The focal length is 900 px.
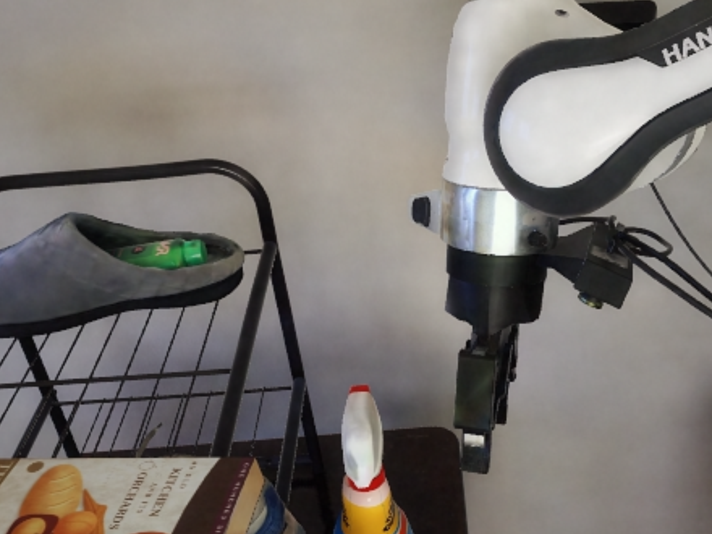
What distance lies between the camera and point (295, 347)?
96.3 centimetres

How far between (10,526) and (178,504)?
0.11 metres

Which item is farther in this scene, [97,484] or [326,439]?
[326,439]

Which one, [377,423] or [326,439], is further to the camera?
[326,439]

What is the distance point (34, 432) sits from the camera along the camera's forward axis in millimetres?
966

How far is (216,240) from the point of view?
0.86 meters

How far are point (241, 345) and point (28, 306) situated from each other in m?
0.20

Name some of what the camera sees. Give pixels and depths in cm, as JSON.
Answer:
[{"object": "book", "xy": [55, 515], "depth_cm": 58.0}]

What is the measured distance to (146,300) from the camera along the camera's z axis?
2.675 feet

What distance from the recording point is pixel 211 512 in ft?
1.83

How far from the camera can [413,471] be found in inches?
40.91

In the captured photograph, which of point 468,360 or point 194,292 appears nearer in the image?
point 468,360

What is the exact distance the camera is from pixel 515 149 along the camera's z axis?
50.6 centimetres

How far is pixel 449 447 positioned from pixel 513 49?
0.59m

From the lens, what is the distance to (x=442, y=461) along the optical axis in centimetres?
104.7

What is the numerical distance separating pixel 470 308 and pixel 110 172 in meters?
0.39

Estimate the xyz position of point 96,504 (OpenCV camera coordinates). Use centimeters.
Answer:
(-16.8, 15.4, 58.3)

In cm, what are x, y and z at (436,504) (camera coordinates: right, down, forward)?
(9.0, 26.7, 99.2)
